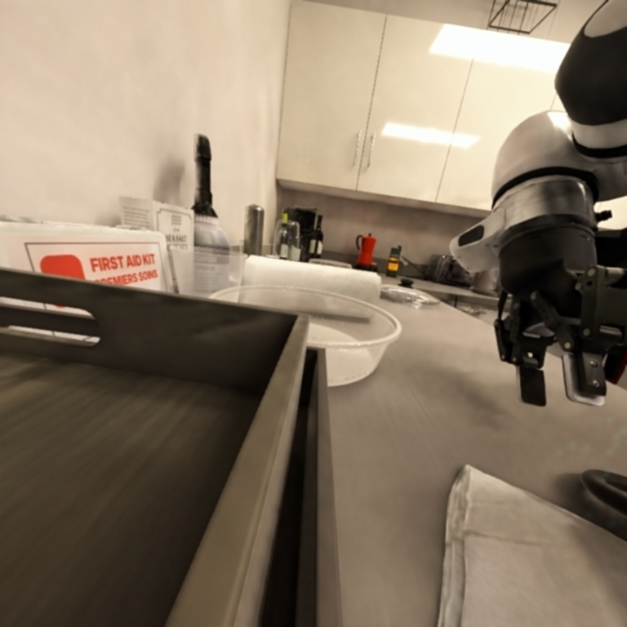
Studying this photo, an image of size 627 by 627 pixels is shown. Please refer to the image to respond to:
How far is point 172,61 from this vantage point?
0.431 metres

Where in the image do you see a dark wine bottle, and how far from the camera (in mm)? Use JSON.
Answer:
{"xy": [318, 234], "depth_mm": 1393}

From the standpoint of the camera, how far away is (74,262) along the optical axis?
209 millimetres

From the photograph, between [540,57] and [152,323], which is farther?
[540,57]

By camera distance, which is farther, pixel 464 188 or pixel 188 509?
pixel 464 188

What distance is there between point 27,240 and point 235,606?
0.876 feet

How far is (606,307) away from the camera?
0.589ft

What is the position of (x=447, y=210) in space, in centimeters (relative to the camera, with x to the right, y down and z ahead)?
(89.0, -68.4, 158.4)

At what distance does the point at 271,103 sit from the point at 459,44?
1.012 m

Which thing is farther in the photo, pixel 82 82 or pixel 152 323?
pixel 82 82

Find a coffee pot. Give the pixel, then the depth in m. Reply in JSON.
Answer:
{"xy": [370, 242], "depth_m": 1.547}

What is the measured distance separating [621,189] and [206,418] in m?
0.435

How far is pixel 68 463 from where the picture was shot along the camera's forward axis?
63mm

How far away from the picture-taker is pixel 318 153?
1.355 metres

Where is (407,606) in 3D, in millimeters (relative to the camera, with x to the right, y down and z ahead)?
(42, 129, 105)

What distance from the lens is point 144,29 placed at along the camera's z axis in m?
0.363

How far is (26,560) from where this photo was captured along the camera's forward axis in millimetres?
45

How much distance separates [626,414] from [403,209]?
164.7 cm

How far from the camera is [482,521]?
0.452 feet
